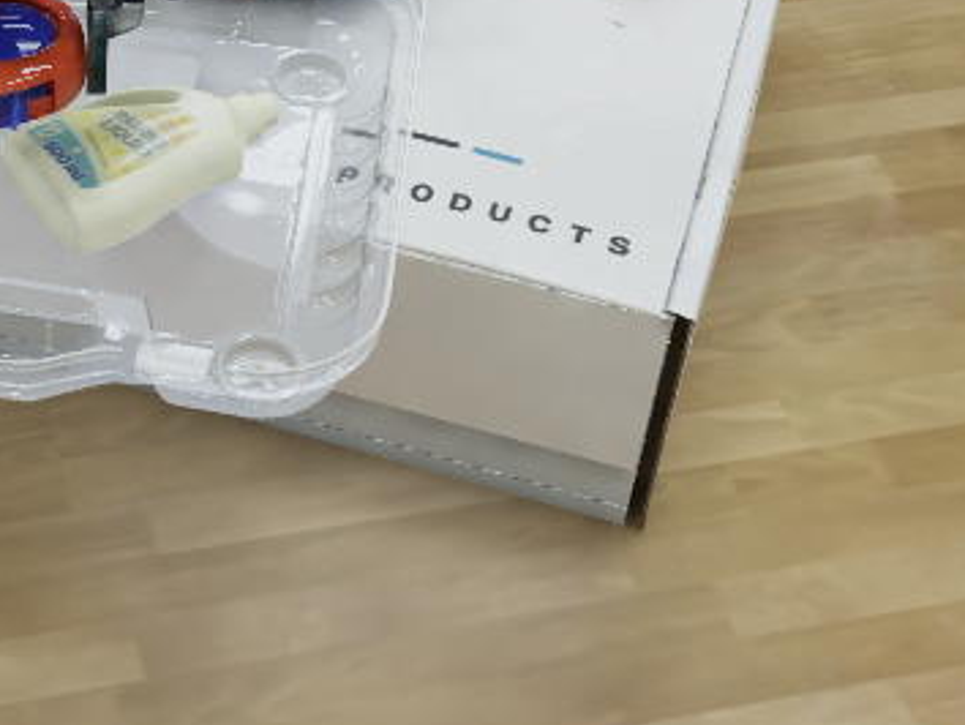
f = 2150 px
Quick one: depth of the bottle at 83,194?
A: 52 cm
B: 74 cm
C: 107 cm
=> B
What would a ruler say the bottle at 83,194 is, lengthwise?
A: 5 cm
B: 10 cm
=> B
